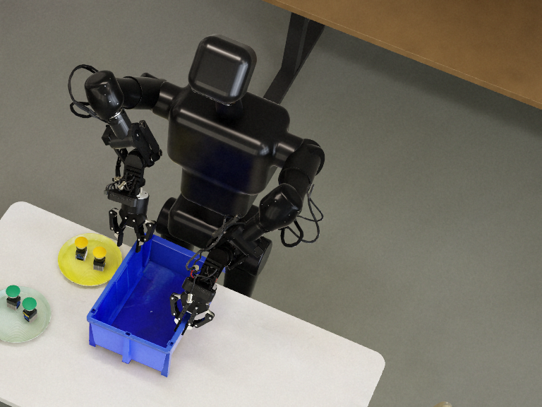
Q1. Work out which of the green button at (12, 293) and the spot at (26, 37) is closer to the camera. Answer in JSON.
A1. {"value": "green button at (12, 293)"}

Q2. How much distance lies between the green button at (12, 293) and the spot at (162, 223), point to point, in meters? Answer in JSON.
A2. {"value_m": 0.56}

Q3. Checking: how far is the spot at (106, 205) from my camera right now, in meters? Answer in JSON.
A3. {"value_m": 4.69}

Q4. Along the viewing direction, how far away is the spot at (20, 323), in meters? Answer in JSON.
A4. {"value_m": 3.49}

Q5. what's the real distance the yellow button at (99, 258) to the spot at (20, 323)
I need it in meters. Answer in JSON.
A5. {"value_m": 0.29}

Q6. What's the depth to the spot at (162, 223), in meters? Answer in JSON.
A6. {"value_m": 3.82}

